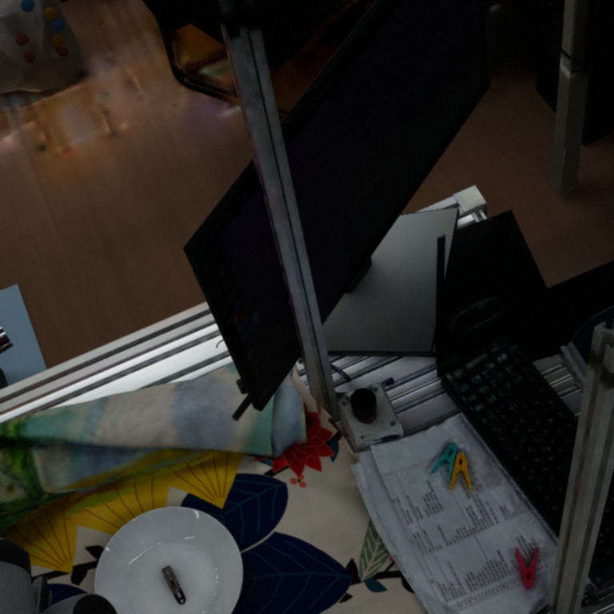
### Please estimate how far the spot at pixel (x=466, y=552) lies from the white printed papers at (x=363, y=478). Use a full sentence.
The estimated distance from the white printed papers at (x=363, y=478) to the spot at pixel (x=466, y=552) is 0.17 m.

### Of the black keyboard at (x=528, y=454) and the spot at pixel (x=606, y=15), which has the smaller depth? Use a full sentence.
Comparing how far the black keyboard at (x=528, y=454) and the spot at pixel (x=606, y=15) are from the camera, the nearer is the black keyboard at (x=528, y=454).

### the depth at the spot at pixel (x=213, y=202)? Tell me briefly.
The spot at pixel (x=213, y=202) sits 2.99 m from the camera.

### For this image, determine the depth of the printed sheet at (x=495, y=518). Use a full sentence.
The printed sheet at (x=495, y=518) appears at a camera distance of 1.74 m.

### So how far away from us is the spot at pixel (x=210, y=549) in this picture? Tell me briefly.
The depth of the spot at pixel (x=210, y=549) is 1.76 m.

